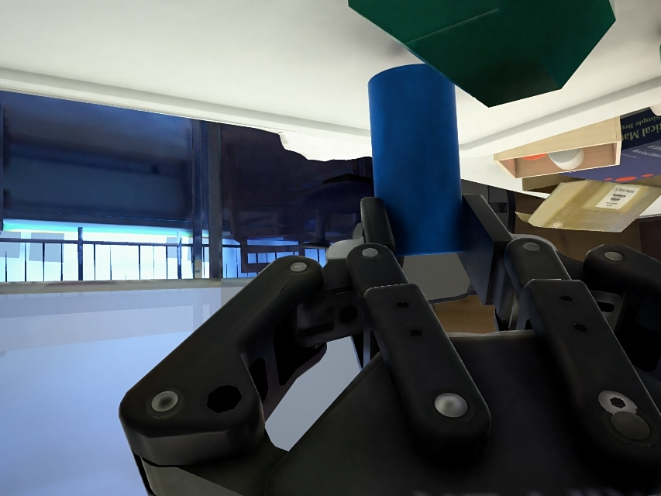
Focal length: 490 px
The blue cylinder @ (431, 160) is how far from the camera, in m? 0.152 metres
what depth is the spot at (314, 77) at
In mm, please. 193 millimetres
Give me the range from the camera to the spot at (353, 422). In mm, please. 80 millimetres
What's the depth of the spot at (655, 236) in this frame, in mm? 1706 millimetres
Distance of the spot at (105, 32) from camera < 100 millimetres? no
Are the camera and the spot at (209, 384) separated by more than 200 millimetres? no
